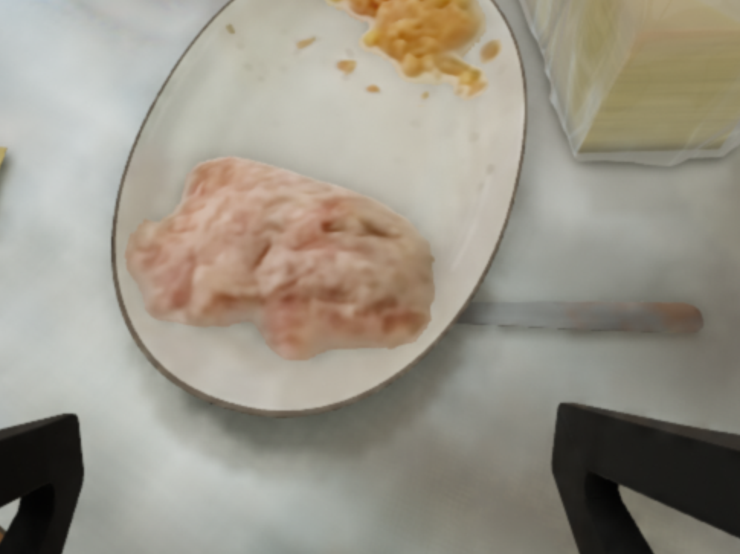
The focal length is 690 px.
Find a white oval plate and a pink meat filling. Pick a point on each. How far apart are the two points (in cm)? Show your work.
White oval plate: at (450, 153), depth ≈ 38.2 cm
Pink meat filling: at (232, 225), depth ≈ 33.4 cm
Offset across the image ≈ 12.3 cm
Depth offset = 38.2 − 33.4 = 4.8 cm
Total distance = √(offset across the image² + depth offset²) = √(12.3² + 4.8²) = 13.2 cm
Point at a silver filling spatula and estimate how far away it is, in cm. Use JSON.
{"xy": [485, 312], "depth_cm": 34.0}
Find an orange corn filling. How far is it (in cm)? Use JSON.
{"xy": [415, 38], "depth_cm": 42.0}
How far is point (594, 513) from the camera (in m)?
0.112
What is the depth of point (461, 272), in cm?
32.7
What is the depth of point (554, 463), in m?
0.129
